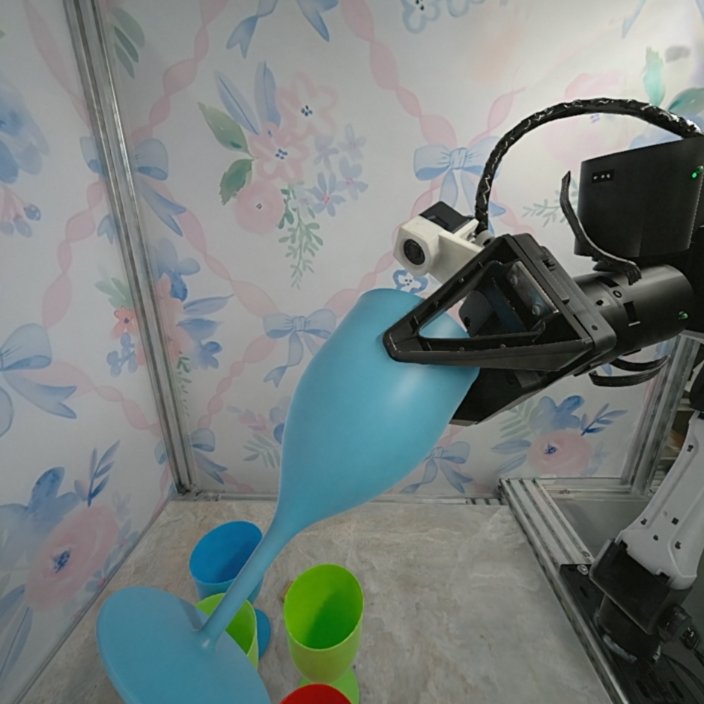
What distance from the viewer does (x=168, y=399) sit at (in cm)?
66.8

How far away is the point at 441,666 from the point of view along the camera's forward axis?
420 millimetres

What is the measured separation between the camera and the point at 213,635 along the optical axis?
0.400 feet

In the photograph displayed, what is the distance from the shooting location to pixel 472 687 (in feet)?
1.313

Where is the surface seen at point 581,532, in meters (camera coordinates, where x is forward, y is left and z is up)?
(0.596, -0.437, -0.341)

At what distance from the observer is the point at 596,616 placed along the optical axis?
1.461 ft

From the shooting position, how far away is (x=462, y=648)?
1.431 feet

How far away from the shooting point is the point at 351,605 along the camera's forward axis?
0.379m

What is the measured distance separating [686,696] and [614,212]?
582mm

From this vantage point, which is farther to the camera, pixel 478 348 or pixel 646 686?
pixel 646 686

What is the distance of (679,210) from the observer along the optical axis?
16.4cm

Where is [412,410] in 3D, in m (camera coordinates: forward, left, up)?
(0.136, -0.026, -0.025)

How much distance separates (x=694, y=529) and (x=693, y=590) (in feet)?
0.938

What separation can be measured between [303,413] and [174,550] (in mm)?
619

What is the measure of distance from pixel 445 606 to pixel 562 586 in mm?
197

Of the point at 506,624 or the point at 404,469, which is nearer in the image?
the point at 404,469

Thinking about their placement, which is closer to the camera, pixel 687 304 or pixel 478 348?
pixel 478 348
